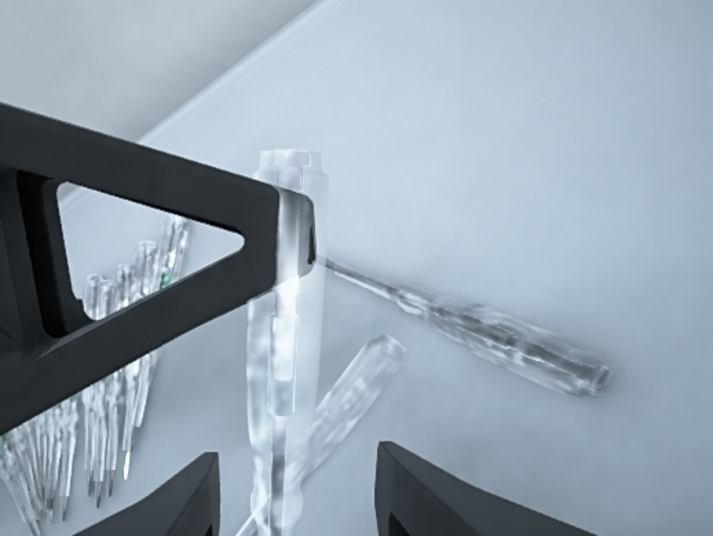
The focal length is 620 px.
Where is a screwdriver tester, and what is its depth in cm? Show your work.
Location: (289, 358)
Opposite edges: (248, 430), (311, 432)
Size in pixels = sqrt((311 - 248)^2 + (432 - 430)^2) = 63 px
Real size ≈ 1.4 cm
Distance from the camera = focal length * real size / size in pixels = 620 * 1.4 / 63 = 13.8 cm
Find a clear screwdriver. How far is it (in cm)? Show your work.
Location: (343, 393)
Opposite edges: (327, 393), (359, 418)
Size in pixels = sqrt((359 - 327)^2 + (418 - 393)^2) = 41 px
Real size ≈ 1.7 cm
Distance from the camera = focal length * real size / size in pixels = 620 * 1.7 / 41 = 25.7 cm
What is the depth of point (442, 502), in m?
0.08
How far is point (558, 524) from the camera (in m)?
0.07
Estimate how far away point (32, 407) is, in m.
0.12
